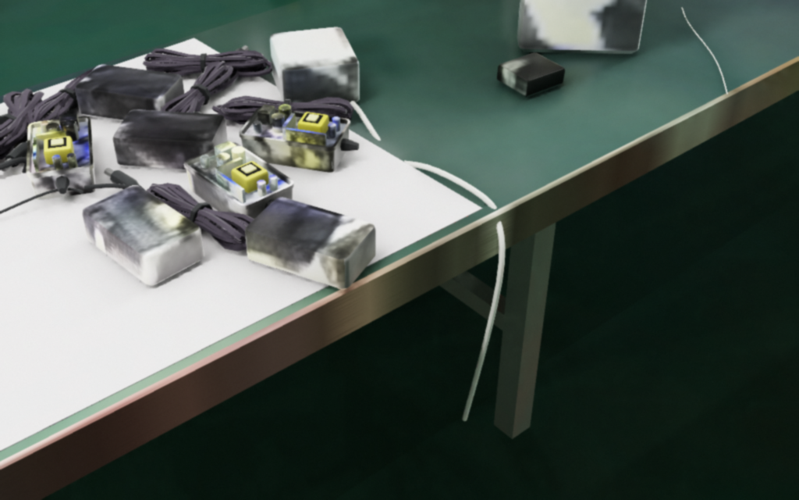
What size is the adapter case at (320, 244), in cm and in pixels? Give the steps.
True size ≈ 7.4 cm
Opposite edges: (251, 222), (370, 260)
Size in the image = √((370 - 251)² + (260 - 222)²) = 125 px
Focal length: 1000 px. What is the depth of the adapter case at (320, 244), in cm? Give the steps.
Depth = focal length · true size / size in the image = 1000 · 7.4 / 125 = 59.2 cm
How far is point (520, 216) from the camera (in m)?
0.656
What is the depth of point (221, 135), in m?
0.681
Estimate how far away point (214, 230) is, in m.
0.601
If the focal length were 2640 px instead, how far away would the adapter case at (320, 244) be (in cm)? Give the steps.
Depth = focal length · true size / size in the image = 2640 · 7.4 / 125 = 156.3 cm
